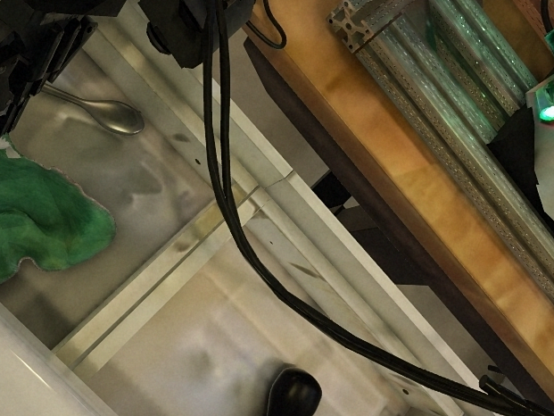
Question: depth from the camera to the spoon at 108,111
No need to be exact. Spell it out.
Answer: forty-eight centimetres

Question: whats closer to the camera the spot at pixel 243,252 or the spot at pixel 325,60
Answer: the spot at pixel 243,252

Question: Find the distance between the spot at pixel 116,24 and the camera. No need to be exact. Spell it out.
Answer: forty-three centimetres

